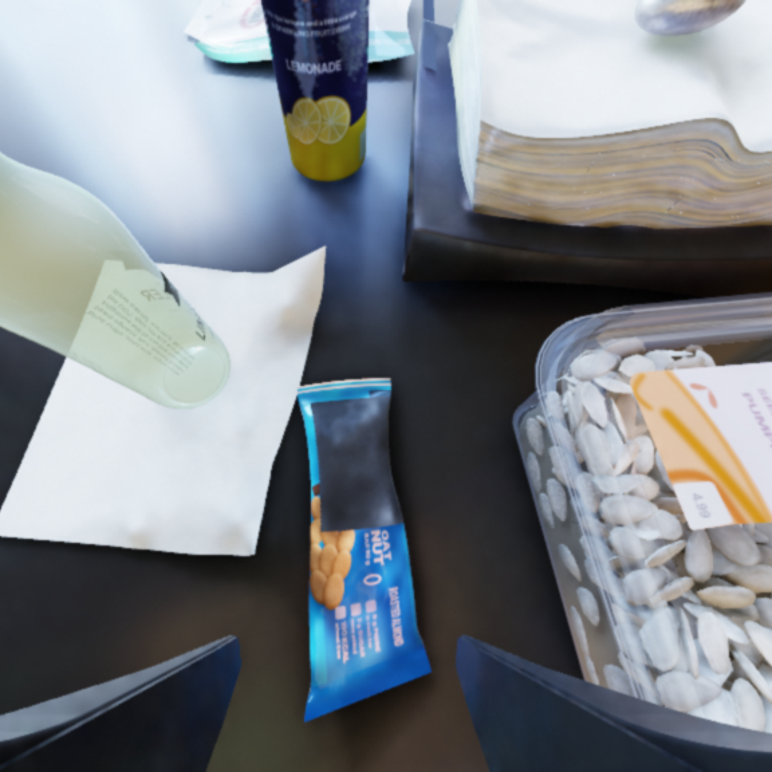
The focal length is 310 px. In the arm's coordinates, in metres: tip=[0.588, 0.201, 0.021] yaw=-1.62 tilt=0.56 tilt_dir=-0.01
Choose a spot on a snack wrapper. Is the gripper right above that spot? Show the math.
Snack wrapper: at (349, 487)
Where the gripper would land: (350, 609)
Offset right in the image: about 0.000 m
Offset up in the image: about 0.049 m
Image right, in the arm's axes = (cos(yaw), sin(yaw)) = (cos(-1.62), sin(-1.62)) = (-0.049, -0.999)
Image up, in the arm's axes = (-sin(yaw), cos(yaw)) = (0.999, -0.049)
Move = offset right * image right + offset up * image up = 0.000 * (-0.049, -0.999) + 0.049 * (0.999, -0.049) = (0.049, -0.002) m
New position = tip + move = (0.588, 0.201) + (0.049, -0.002) = (0.637, 0.199) m
Length of the move = sqrt(0.049^2 + (-0.002)^2) = 0.049 m
Lined up (within 0.02 m)? 0.049 >= 0.02, so no
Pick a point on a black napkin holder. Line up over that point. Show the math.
Black napkin holder: at (693, 262)
Where the gripper would land: (350, 609)
Offset right in the image: about 0.179 m
Offset up in the image: about 0.160 m
Image right, in the arm's axes = (cos(yaw), sin(yaw)) = (cos(-1.62), sin(-1.62)) = (-0.049, -0.999)
Image up, in the arm's axes = (-sin(yaw), cos(yaw)) = (0.999, -0.049)
Move = offset right * image right + offset up * image up = 0.179 * (-0.049, -0.999) + 0.160 * (0.999, -0.049) = (0.151, -0.187) m
New position = tip + move = (0.588, 0.201) + (0.151, -0.187) = (0.739, 0.014) m
Length of the move = sqrt(0.151^2 + (-0.187)^2) = 0.240 m
Lined up before moving (within 0.02 m)? 0.240 >= 0.02, so no
